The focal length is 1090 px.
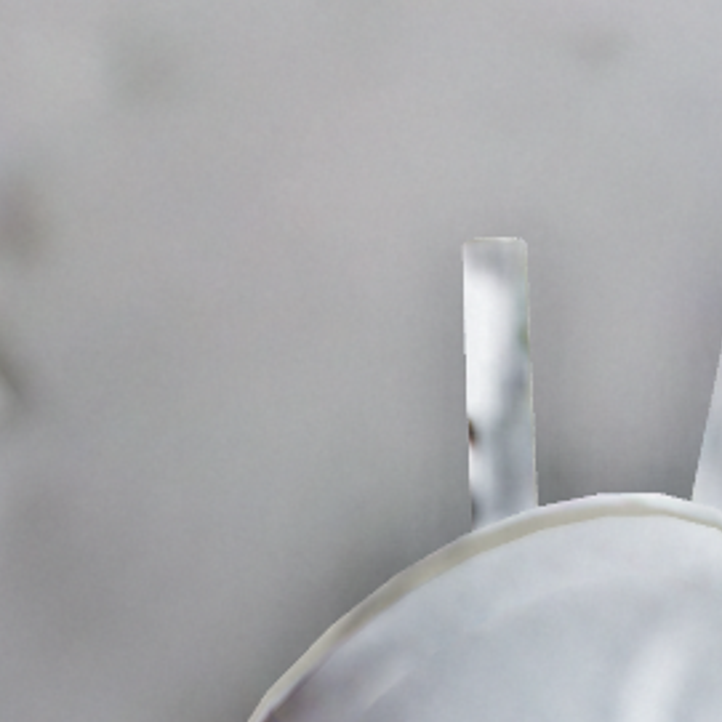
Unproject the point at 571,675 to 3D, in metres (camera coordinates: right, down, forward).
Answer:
(0.015, 0.022, 0.078)

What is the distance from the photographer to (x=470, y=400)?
89mm

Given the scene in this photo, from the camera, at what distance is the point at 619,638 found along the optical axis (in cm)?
7.8

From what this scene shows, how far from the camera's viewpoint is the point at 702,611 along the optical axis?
77 mm

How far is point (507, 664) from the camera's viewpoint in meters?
0.079

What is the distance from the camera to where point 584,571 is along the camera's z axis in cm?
7.9

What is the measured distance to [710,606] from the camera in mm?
77

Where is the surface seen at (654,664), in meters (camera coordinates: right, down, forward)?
(0.021, 0.021, 0.077)

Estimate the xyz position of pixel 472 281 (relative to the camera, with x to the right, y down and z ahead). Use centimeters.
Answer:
(0.9, -0.7, 8.9)

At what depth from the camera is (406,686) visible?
0.080 m

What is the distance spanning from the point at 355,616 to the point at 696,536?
0.026 metres

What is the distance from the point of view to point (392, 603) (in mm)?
83

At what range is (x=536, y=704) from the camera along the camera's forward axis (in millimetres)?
78
